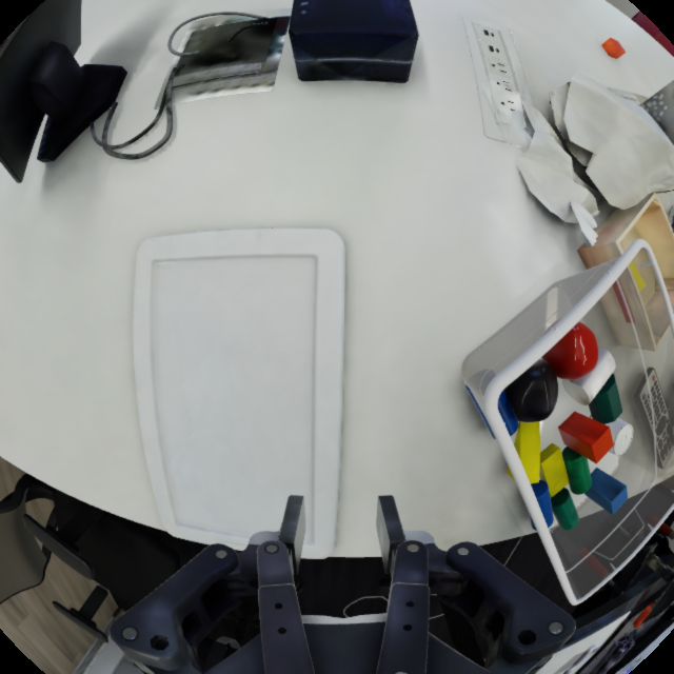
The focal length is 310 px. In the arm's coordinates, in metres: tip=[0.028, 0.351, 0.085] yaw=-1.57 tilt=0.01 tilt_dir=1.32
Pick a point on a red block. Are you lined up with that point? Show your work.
Red block: pixel (591, 434)
Spot straight below the gripper: (340, 426)
Offset right in the image ≈ 0.247 m
Offset up in the image ≈ -0.014 m
Image right, in the arm's axes = (cos(yaw), sin(yaw)) = (cos(-1.57), sin(-1.57)) = (0.001, -1.000)
Image up, in the arm's axes = (-sin(yaw), cos(yaw)) = (1.000, 0.001)
Move = offset right × image right + offset up × image up = 0.247 × (0.001, -1.000) + (-0.014) × (1.000, 0.001) = (-0.014, -0.247) m
Goal = tip + move = (0.028, 0.351) + (-0.014, -0.247) = (0.014, 0.104) m
Distance to move = √((-0.014)² + (-0.247)²) = 0.247 m
Lined up (within 0.02 m)? 0.247 ≥ 0.02, so no
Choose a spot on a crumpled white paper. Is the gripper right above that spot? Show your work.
Crumpled white paper: pixel (539, 161)
Spot straight below the gripper: (340, 426)
Offset right in the image ≈ 0.209 m
Offset up in the image ≈ 0.263 m
Image right, in the arm's axes = (cos(yaw), sin(yaw)) = (cos(-1.57), sin(-1.57)) = (0.001, -1.000)
Image up, in the arm's axes = (-sin(yaw), cos(yaw)) = (1.000, 0.001)
Move = offset right × image right + offset up × image up = 0.209 × (0.001, -1.000) + 0.263 × (1.000, 0.001) = (0.263, -0.209) m
Goal = tip + move = (0.028, 0.351) + (0.263, -0.209) = (0.291, 0.142) m
Distance to move = √(0.263² + (-0.209)²) = 0.336 m
Lined up (within 0.02 m)? 0.336 ≥ 0.02, so no
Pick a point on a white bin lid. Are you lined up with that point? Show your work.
White bin lid: pixel (222, 306)
Spot straight below the gripper: (340, 426)
Offset right in the image ≈ -0.102 m
Offset up in the image ≈ 0.104 m
Image right, in the arm's axes = (cos(yaw), sin(yaw)) = (cos(-1.57), sin(-1.57)) = (0.001, -1.000)
Image up, in the arm's axes = (-sin(yaw), cos(yaw)) = (1.000, 0.001)
Move = offset right × image right + offset up × image up = -0.102 × (0.001, -1.000) + 0.104 × (1.000, 0.001) = (0.104, 0.102) m
Goal = tip + move = (0.028, 0.351) + (0.104, 0.102) = (0.132, 0.453) m
Distance to move = √(0.104² + 0.102²) = 0.146 m
Lined up (within 0.02 m)? 0.146 ≥ 0.02, so no
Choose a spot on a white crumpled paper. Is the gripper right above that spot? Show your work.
White crumpled paper: pixel (637, 165)
Spot straight below the gripper: (340, 426)
Offset right in the image ≈ 0.314 m
Offset up in the image ≈ 0.265 m
Image right, in the arm's axes = (cos(yaw), sin(yaw)) = (cos(-1.57), sin(-1.57)) = (0.001, -1.000)
Image up, in the arm's axes = (-sin(yaw), cos(yaw)) = (1.000, 0.001)
Move = offset right × image right + offset up × image up = 0.314 × (0.001, -1.000) + 0.265 × (1.000, 0.001) = (0.265, -0.314) m
Goal = tip + move = (0.028, 0.351) + (0.265, -0.314) = (0.293, 0.037) m
Distance to move = √(0.265² + (-0.314)²) = 0.411 m
Lined up (within 0.02 m)? 0.411 ≥ 0.02, so no
